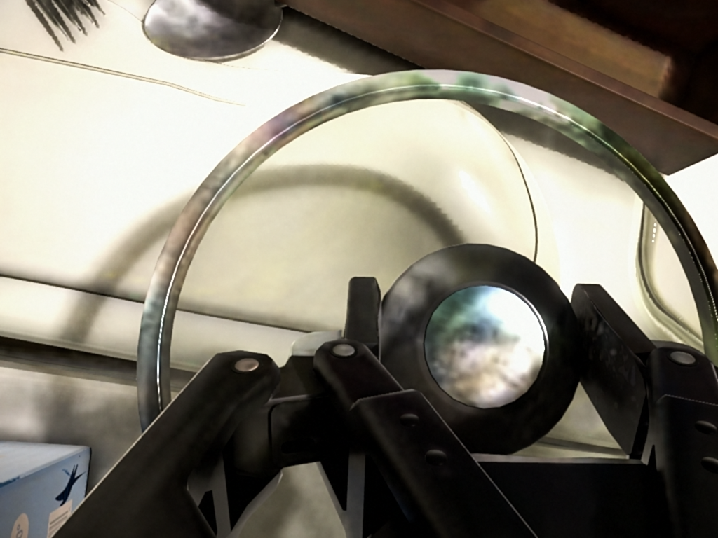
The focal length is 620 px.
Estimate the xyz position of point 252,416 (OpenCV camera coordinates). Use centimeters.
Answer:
(-2.0, 2.7, 11.4)

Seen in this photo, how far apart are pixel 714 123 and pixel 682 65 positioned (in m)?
0.07

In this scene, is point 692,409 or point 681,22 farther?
point 681,22

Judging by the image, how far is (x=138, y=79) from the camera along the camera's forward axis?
0.994 ft

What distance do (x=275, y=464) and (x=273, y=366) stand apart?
0.02 metres

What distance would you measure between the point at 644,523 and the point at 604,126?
162 mm

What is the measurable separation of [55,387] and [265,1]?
0.701 feet

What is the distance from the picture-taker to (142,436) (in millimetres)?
96

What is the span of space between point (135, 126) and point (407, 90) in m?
0.15

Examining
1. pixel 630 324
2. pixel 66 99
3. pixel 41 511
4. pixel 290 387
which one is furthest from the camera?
pixel 66 99

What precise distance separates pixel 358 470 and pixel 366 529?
0.01 meters

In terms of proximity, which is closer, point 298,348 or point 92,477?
point 298,348

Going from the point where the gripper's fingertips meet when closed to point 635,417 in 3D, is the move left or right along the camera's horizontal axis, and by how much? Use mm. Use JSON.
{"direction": "right", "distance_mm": 26}

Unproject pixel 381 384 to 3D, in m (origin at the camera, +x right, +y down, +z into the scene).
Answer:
(0.004, 0.020, 0.110)

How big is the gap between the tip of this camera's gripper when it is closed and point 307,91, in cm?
17.5

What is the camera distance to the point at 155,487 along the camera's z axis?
0.09 metres

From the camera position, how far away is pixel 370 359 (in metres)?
0.12

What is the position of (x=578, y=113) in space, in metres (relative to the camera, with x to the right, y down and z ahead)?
(0.076, -0.054, 0.215)

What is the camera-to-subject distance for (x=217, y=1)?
0.31 m

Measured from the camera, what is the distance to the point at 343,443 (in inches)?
4.76

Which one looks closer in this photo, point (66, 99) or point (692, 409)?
point (692, 409)

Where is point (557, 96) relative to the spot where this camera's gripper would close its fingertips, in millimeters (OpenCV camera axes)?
(64, -92, 122)

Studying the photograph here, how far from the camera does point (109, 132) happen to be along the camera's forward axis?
0.980 ft

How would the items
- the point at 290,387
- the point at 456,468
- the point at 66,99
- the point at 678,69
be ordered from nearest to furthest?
the point at 456,468
the point at 290,387
the point at 66,99
the point at 678,69

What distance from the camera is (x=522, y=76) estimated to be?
28.8cm

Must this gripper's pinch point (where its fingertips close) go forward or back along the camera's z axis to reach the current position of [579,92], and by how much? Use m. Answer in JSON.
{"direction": "forward", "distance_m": 0.112}

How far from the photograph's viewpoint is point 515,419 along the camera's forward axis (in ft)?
0.49
